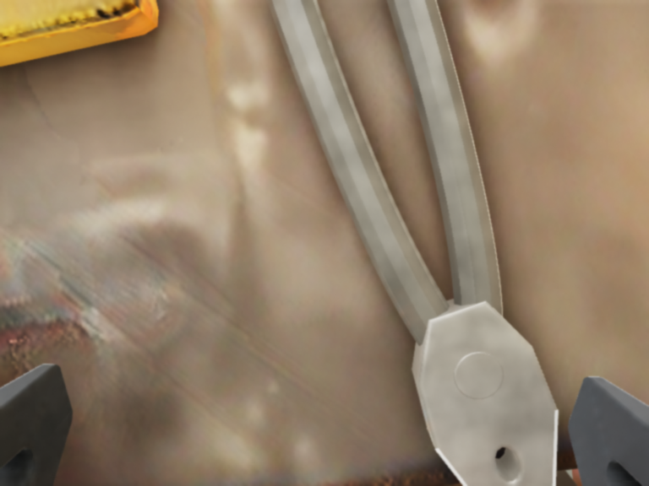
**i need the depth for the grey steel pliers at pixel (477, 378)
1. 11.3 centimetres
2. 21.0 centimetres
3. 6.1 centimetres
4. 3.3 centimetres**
1

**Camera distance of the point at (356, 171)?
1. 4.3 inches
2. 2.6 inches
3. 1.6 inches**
1

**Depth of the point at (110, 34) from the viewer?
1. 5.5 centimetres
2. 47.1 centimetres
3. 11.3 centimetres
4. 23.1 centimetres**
3

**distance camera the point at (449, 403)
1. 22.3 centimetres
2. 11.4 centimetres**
2

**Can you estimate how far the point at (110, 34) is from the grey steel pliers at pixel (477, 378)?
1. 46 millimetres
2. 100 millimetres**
2

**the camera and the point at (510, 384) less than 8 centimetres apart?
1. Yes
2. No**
2

